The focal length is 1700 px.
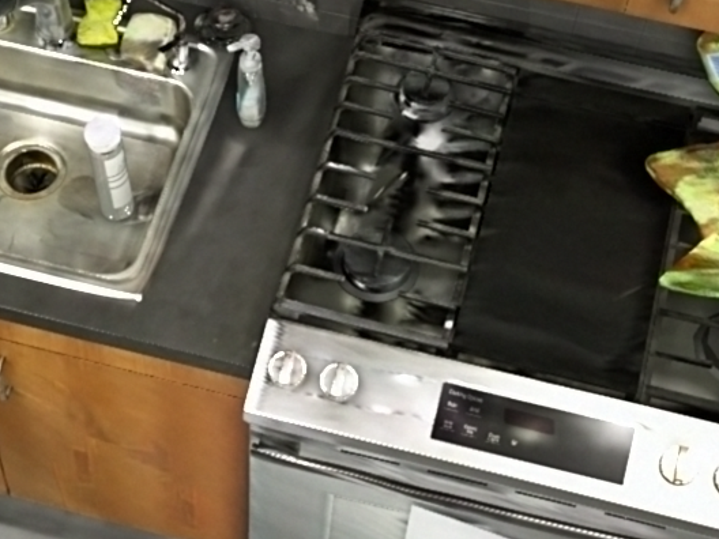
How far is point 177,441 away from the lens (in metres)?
2.68

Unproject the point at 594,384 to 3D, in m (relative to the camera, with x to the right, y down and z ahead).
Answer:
(0.310, 0.153, 2.267)

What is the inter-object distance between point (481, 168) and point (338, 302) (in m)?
0.29

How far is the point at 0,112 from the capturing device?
2725 millimetres

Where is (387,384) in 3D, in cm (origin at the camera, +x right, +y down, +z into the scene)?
(3.7, 15.5, 228.2)

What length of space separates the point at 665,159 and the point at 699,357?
29.1 centimetres

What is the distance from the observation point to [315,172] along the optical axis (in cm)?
243.8

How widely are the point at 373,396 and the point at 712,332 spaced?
1.553 ft

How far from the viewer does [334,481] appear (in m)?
2.47

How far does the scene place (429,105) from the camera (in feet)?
8.28

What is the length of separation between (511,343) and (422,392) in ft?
0.44

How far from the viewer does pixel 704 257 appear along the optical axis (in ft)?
7.72

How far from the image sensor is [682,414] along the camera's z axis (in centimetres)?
228.7

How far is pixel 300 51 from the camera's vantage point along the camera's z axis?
2670 mm
